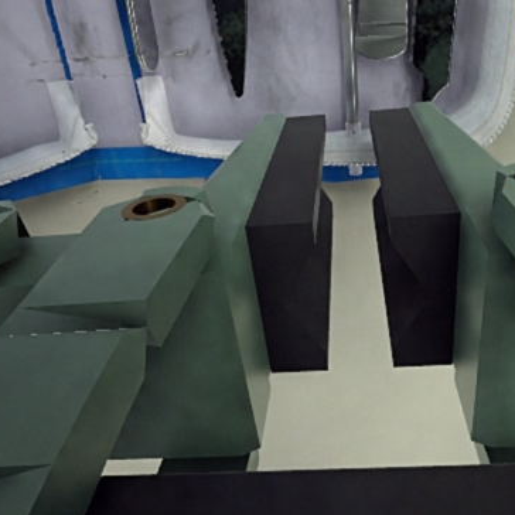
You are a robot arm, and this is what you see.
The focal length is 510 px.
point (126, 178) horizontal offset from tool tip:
left: 5 centimetres
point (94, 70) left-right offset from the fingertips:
left: 6 centimetres
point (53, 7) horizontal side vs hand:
left
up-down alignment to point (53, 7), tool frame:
up: 3 centimetres
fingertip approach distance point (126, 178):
2 centimetres
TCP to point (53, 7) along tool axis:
2 centimetres
